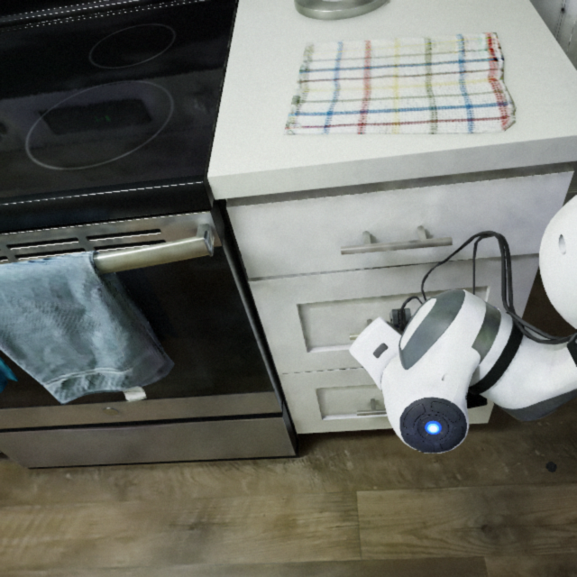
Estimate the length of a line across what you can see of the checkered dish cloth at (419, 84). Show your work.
Actual size ≈ 28.3 cm
Edge pixels: (294, 89), (504, 82)
Size in the image = √((504 − 294)² + (89 − 82)²) = 210 px
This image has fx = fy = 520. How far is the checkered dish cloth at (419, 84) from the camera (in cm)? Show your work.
Distance = focal length × actual size ÷ size in the image = 520 × 28.3 ÷ 210 = 70.1 cm
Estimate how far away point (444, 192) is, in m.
0.69
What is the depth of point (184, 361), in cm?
99.3
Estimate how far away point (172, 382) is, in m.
1.06
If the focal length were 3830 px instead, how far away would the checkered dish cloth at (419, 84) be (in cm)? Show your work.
Distance = focal length × actual size ÷ size in the image = 3830 × 28.3 ÷ 210 = 516.1 cm
